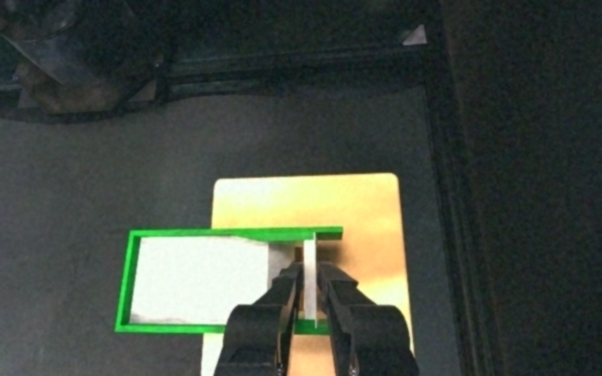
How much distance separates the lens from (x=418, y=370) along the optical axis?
0.099 metres

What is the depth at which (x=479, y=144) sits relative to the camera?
292 millimetres

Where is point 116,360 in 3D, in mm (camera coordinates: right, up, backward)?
(-197, -184, -329)

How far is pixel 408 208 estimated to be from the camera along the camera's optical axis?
0.342 metres

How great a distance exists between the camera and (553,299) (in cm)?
20.3

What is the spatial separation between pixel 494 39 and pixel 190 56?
0.360 meters

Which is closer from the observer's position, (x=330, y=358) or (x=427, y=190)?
(x=330, y=358)

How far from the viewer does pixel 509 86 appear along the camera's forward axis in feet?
0.789

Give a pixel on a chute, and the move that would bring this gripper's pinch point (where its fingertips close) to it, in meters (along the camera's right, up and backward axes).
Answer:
[185, 295], offset (-0.076, -0.016, -0.001)

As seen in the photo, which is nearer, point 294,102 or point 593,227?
point 593,227

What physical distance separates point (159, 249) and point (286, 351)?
10.8cm

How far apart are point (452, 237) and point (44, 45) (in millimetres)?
467

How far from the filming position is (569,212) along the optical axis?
7.33 inches

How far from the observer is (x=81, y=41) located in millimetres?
335

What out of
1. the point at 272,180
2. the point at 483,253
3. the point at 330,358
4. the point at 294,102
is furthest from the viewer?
the point at 294,102

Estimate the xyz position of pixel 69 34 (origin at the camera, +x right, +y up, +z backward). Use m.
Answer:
(-0.243, 0.161, -0.324)

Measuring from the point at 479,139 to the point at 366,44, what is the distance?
19.9cm

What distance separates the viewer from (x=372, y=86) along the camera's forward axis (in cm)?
38.7
